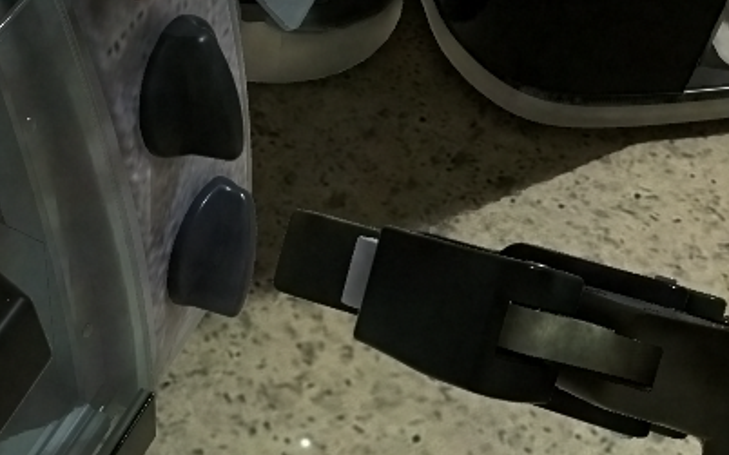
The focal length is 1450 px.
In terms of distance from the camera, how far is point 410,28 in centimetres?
61.9

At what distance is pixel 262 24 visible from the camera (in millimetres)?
563

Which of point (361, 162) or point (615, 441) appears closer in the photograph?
point (615, 441)

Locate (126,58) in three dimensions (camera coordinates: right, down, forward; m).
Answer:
(-0.059, -0.042, 0.364)

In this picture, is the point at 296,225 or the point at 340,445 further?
the point at 340,445

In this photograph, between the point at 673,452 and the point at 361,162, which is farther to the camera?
the point at 361,162

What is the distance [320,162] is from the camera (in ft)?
1.86

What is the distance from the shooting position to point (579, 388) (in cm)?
30.9

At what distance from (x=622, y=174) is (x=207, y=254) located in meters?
0.22

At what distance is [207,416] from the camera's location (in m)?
0.49

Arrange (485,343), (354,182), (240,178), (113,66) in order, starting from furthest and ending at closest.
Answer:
(354,182) → (240,178) → (113,66) → (485,343)

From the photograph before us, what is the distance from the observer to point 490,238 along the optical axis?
556 millimetres

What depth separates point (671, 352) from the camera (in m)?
0.30

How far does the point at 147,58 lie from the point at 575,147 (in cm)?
25.7

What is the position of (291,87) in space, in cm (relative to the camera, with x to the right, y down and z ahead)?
(-3.0, -5.6, 59.0)

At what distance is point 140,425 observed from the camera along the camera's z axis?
0.42 m

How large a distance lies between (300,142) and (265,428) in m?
0.13

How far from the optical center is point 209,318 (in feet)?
1.70

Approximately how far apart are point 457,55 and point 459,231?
0.08 metres

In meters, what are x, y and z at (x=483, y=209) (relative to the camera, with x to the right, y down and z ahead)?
(0.046, -0.007, 0.564)

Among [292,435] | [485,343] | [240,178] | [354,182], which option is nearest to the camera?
[485,343]

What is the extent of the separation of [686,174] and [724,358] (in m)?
0.30

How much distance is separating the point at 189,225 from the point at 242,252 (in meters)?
0.02
